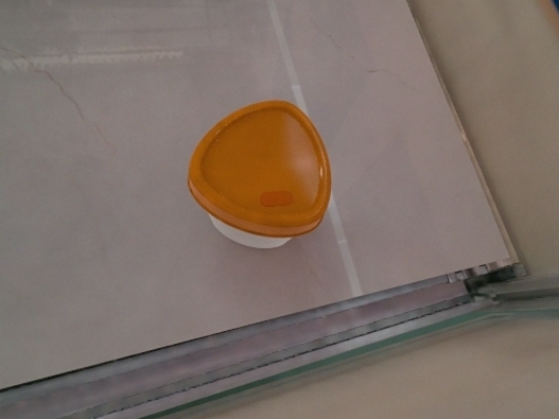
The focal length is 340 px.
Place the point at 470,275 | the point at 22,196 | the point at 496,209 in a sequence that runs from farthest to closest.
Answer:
the point at 496,209 > the point at 470,275 > the point at 22,196

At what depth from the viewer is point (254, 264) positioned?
0.307 m

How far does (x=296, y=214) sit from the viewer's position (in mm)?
211

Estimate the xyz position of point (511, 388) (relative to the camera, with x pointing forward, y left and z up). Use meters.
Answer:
(0.177, -0.128, -0.099)

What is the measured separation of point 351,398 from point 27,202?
0.307 m

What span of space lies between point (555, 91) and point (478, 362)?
24.9cm

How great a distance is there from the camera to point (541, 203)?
32.6 centimetres

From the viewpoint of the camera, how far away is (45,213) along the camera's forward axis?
11.66 inches

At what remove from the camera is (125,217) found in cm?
30.4

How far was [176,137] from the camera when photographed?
1.102 feet

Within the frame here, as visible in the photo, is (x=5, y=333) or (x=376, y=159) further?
(x=376, y=159)

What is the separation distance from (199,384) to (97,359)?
0.093 metres

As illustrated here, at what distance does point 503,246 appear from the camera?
351 millimetres

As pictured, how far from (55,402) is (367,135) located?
1.252 feet

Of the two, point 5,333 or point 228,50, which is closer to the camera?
point 5,333

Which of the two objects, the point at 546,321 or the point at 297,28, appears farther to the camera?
the point at 297,28

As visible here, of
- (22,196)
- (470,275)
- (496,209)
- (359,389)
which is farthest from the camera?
(496,209)

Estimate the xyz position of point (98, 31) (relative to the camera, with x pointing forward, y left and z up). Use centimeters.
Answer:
(36.1, 18.5, 18.2)

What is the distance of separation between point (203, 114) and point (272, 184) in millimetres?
171

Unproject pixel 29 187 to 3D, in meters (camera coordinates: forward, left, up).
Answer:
(0.301, 0.214, 0.019)

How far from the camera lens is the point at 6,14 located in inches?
13.84

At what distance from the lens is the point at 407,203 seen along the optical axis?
1.150 feet

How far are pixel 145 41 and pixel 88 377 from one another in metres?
0.322
